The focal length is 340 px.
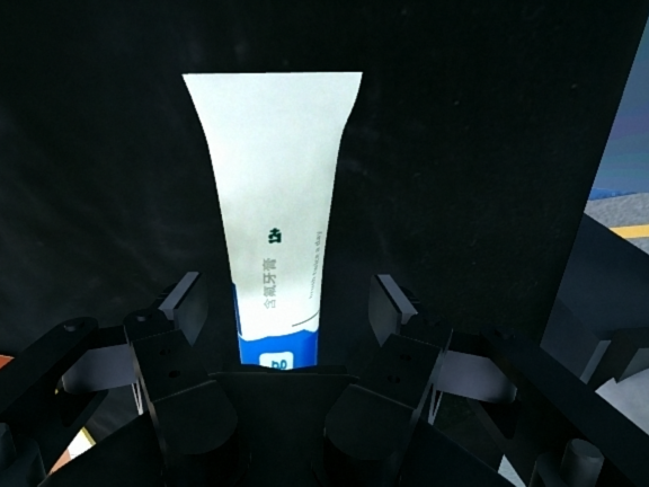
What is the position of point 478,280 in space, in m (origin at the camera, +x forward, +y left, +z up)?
(0.303, -0.125, -0.030)

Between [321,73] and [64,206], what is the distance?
0.763 feet

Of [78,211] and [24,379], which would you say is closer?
[24,379]

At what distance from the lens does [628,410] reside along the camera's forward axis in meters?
0.348

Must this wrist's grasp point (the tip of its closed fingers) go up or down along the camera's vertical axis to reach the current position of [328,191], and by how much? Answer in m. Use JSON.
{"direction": "up", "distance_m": 0.041}

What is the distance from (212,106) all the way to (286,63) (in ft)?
0.393

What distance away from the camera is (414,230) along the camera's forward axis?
27.2 centimetres

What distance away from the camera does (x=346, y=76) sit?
113 mm

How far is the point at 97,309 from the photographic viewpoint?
0.290 m

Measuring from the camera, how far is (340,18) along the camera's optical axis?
192mm

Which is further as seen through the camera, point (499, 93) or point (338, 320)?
point (338, 320)

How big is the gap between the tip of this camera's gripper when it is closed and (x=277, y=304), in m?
0.016

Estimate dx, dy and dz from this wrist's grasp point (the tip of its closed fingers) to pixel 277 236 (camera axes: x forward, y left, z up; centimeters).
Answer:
(-2.9, 0.0, 2.4)

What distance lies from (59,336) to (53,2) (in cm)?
19.6

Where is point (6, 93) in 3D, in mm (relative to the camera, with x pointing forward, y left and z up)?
(191, 201, 95)

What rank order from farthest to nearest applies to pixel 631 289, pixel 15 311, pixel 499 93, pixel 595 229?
1. pixel 595 229
2. pixel 631 289
3. pixel 15 311
4. pixel 499 93

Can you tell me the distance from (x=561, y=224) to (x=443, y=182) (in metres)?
0.101

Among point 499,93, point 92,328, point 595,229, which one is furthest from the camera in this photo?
point 595,229

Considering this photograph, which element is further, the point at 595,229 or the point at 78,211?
the point at 595,229

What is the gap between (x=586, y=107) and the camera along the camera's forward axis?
23.4cm

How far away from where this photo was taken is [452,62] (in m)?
0.211

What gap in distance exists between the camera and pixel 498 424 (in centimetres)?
9.7

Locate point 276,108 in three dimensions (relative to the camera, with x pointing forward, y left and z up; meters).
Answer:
(0.108, 0.016, 0.043)

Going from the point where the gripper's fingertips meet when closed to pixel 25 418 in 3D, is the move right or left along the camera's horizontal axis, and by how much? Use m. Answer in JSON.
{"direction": "left", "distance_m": 0.048}

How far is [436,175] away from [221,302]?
0.202 meters

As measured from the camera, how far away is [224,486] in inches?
2.06

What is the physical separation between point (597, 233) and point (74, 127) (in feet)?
1.994
